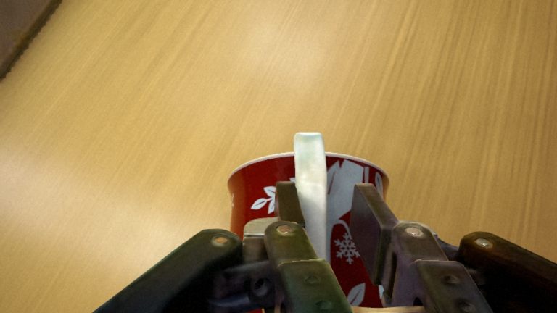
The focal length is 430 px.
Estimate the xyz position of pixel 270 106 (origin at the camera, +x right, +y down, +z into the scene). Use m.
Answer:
(-0.006, -0.038, 0.324)

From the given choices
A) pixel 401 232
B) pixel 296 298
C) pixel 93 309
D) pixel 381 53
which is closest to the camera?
pixel 296 298

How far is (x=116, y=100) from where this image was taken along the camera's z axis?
1.031 feet

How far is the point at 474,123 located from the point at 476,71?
0.052 meters

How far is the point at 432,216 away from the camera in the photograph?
0.978 ft

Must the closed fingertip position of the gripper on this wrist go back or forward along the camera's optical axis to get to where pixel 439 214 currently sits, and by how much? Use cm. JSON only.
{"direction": "forward", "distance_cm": 12.8}

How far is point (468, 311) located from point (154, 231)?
0.731 ft

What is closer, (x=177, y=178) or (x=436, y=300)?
(x=436, y=300)

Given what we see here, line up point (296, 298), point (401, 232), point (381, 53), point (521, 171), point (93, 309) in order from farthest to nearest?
point (381, 53), point (521, 171), point (93, 309), point (401, 232), point (296, 298)

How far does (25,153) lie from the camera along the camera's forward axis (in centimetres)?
29.0

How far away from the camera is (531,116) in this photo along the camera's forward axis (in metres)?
0.343

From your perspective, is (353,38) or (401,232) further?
(353,38)

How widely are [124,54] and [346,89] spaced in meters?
0.173

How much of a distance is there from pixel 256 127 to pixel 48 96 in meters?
0.150

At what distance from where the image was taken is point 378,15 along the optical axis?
374mm

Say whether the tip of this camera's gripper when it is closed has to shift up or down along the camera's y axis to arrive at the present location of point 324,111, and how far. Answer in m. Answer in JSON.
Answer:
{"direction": "up", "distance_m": 0.053}

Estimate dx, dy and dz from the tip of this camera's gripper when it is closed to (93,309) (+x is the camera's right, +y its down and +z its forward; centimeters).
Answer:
(-12.5, 7.0, 8.2)

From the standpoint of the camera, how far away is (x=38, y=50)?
32.7cm

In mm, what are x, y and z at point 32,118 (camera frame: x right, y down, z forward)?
(-171, -27, 302)

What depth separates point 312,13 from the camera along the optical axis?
368 mm

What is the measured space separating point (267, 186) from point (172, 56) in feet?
0.572

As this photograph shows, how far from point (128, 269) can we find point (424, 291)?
213 millimetres

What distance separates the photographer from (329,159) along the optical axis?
8.15 inches

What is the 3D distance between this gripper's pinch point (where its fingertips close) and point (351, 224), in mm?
14

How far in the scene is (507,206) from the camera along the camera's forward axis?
0.306 metres

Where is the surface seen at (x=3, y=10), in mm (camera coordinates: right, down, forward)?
(-193, -102, 304)

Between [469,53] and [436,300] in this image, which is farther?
[469,53]
